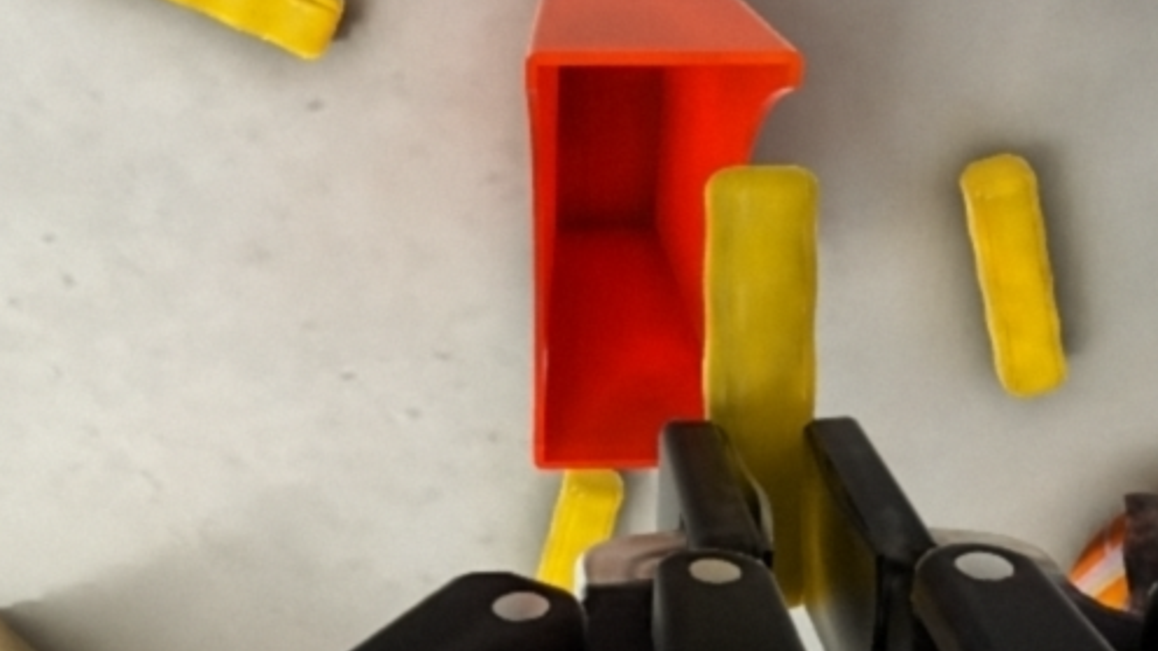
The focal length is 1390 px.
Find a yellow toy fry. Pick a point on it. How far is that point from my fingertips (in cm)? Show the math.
Where the fingertips would meet: pixel (753, 493), depth ≈ 17.2 cm
Yellow toy fry: pixel (750, 208), depth ≈ 16.2 cm
Forward = object depth - fingertip depth = 16.2 - 17.2 = -1.0 cm
Right of the fingertips ≈ -0.3 cm
Down from the fingertips ≈ -3.4 cm
Straight-line distance = √(forward² + right² + down²) = √((-1.0)² + (-0.3)² + (-3.4)²) = 3.6 cm
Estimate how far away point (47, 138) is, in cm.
27.5
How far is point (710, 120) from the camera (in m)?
0.232
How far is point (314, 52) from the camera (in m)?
0.251
